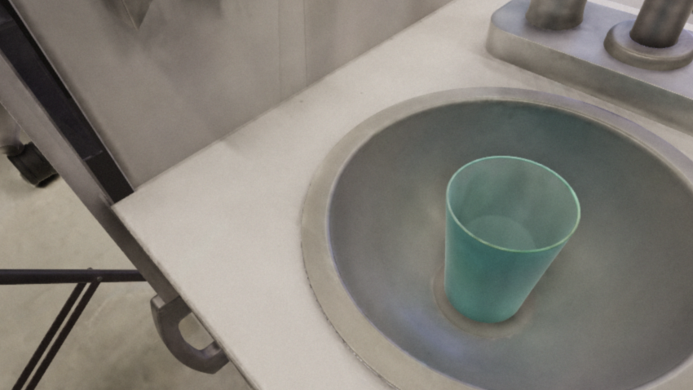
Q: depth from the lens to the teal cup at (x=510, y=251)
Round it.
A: 15 centimetres
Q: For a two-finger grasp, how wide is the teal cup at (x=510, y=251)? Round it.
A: 5 centimetres
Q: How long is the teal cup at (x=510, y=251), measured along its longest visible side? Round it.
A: 7 centimetres
